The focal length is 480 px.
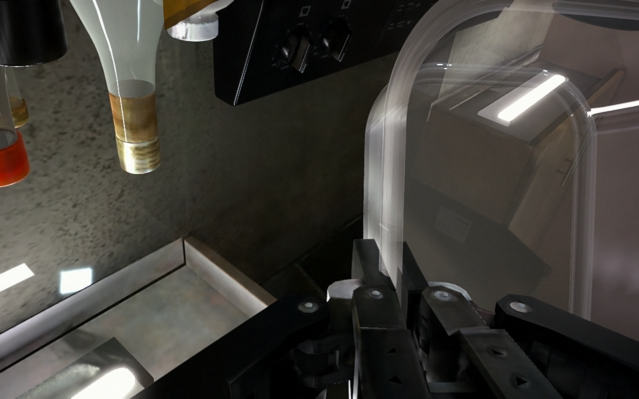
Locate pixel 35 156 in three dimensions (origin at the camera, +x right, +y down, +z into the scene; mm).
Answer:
(-298, -45, 501)

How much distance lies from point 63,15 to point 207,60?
189 mm

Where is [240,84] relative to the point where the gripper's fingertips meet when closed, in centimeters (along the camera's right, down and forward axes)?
(-10.9, -15.3, 36.3)

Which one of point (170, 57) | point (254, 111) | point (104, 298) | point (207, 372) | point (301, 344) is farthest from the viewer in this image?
point (254, 111)

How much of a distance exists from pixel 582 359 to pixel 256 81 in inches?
19.52

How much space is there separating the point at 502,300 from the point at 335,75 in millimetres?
770

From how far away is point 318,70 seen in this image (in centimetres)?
64.1

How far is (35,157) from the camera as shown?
0.503 m

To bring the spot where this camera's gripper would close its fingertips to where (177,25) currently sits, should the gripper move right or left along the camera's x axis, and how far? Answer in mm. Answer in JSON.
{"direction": "left", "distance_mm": 130}

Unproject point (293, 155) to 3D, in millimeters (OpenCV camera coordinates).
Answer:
(-48, -80, 869)

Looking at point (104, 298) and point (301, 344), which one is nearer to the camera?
point (301, 344)

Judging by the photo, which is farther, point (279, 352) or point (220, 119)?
point (220, 119)

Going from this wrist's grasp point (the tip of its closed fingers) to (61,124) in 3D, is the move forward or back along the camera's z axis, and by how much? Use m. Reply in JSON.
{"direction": "forward", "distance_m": 0.335}

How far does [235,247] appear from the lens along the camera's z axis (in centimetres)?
86.5

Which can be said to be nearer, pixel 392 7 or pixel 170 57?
pixel 170 57

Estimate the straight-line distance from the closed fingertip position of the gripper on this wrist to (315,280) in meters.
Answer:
0.872

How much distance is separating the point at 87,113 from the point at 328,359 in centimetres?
49.7

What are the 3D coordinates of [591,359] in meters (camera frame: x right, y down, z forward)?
(0.061, 0.036, 0.107)

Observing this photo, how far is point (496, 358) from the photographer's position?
0.095 meters

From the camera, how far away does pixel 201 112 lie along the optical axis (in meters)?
0.652

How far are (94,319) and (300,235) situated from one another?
0.464 m

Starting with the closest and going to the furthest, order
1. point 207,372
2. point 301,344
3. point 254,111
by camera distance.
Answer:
point 207,372 < point 301,344 < point 254,111

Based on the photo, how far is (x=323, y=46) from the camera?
0.593 metres

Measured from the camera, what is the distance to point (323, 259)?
1.076 m

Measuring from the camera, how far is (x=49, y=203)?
1.770 ft

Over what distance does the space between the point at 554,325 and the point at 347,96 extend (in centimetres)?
83.2

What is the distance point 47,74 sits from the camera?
47.2 centimetres
